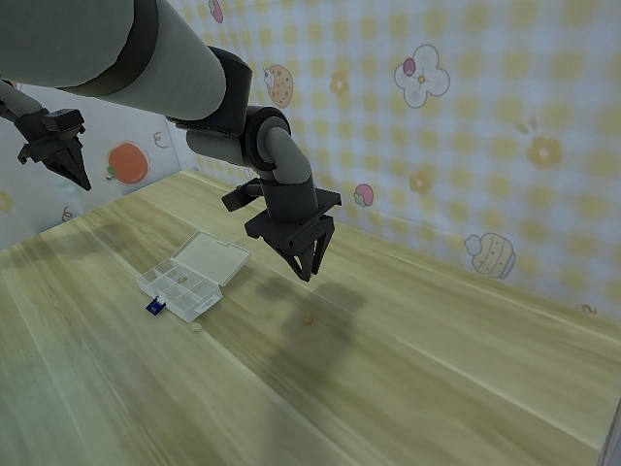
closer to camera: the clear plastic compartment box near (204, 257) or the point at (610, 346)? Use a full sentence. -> The nearer to the camera, of the clear plastic compartment box near (204, 257) and the point at (610, 346), is the point at (610, 346).
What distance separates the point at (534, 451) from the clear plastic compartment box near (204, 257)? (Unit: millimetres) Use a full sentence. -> The direct distance between the point at (534, 451) and the clear plastic compartment box near (204, 257) works out to 486 millimetres.
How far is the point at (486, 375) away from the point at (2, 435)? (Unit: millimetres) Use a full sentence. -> As the crow flies, the point at (486, 375) to the point at (2, 435) is 527 millimetres.
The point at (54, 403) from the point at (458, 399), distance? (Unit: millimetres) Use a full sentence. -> The Euclidean distance from the point at (54, 403) to the point at (458, 399) measures 451 millimetres.
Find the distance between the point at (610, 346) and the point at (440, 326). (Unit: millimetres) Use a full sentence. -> The point at (610, 346) and the point at (440, 326) are 167 millimetres apart.
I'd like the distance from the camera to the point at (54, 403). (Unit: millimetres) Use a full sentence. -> In this image, the depth of the point at (54, 403) is roughly 444 millimetres.
